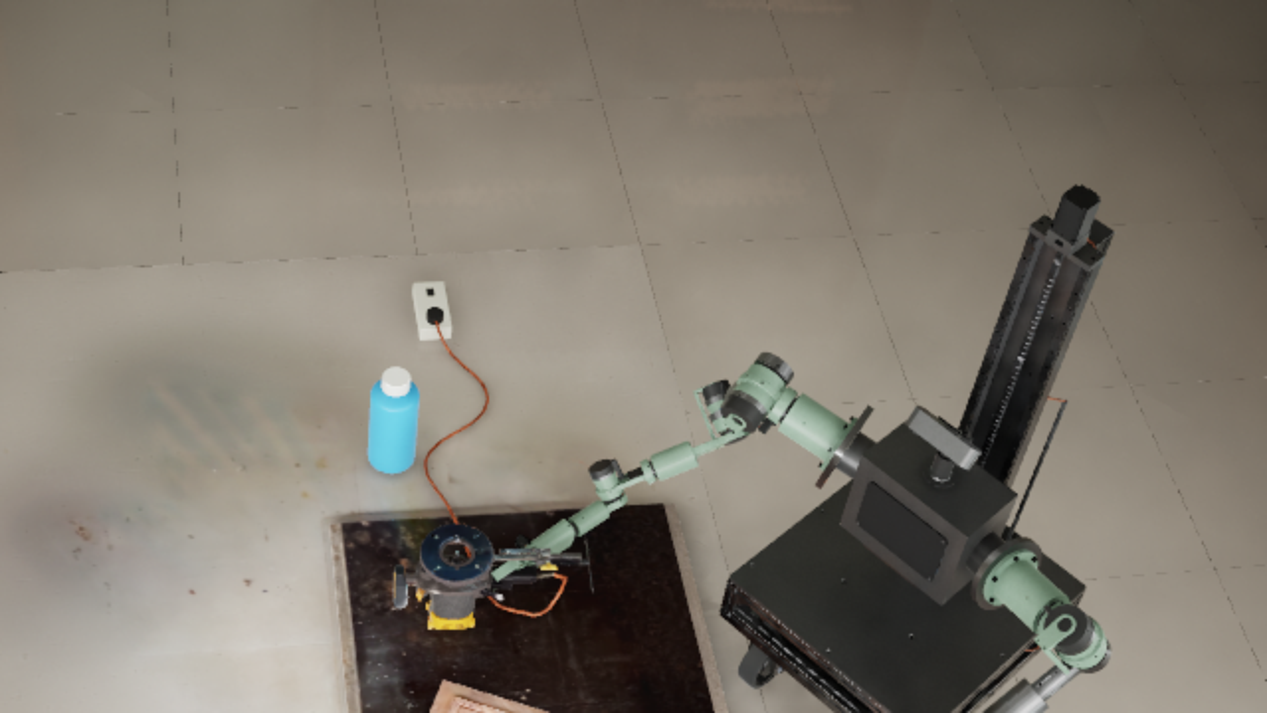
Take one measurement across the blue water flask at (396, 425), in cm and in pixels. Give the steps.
Actual size ≈ 11.3 cm
Opposite edges: (368, 424), (417, 427)
Size in pixels = sqrt((417 - 368)^2 + (427 - 424)^2) = 49 px
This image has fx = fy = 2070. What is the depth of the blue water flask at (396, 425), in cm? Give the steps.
Depth = focal length * actual size / size in pixels = 2070 * 11.3 / 49 = 477.4 cm
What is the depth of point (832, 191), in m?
5.80
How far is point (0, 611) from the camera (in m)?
4.51
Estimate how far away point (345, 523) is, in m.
4.76
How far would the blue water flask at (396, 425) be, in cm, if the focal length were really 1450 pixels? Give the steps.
Depth = focal length * actual size / size in pixels = 1450 * 11.3 / 49 = 334.4 cm
